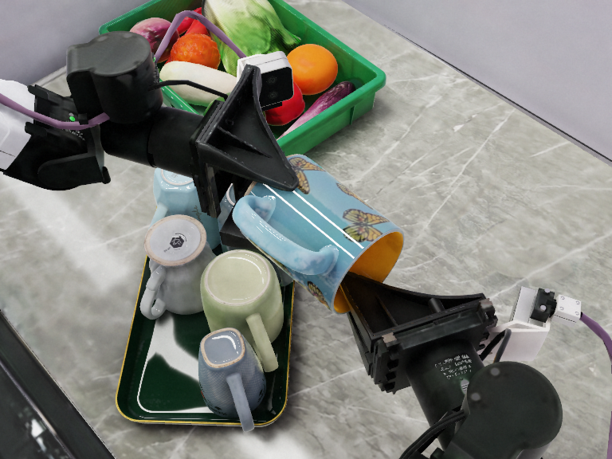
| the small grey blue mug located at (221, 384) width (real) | 7 cm. |
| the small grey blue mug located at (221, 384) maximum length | 10 cm. |
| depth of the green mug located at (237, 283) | 74 cm. |
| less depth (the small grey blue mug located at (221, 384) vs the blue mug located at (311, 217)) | The blue mug. |
